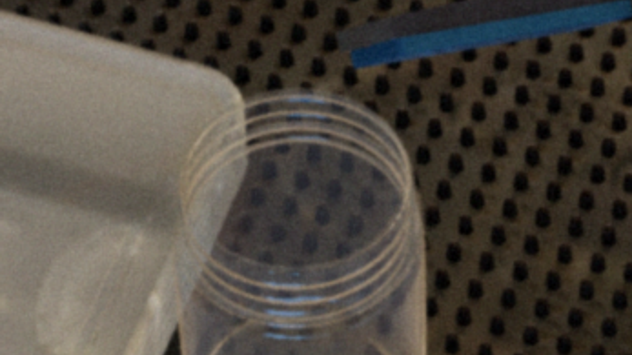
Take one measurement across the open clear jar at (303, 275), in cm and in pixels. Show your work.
True size: about 6.1 cm
Opposite edges: (174, 275), (424, 275)
Apparent size = 424 - 174 = 250 px
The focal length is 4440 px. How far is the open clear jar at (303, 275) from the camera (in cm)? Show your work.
Depth = focal length * true size / apparent size = 4440 * 6.1 / 250 = 108.3 cm
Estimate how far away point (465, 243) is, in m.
1.179
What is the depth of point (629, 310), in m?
1.168
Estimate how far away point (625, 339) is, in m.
1.163
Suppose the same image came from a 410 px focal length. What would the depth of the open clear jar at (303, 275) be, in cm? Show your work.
Depth = focal length * true size / apparent size = 410 * 6.1 / 250 = 10.0 cm
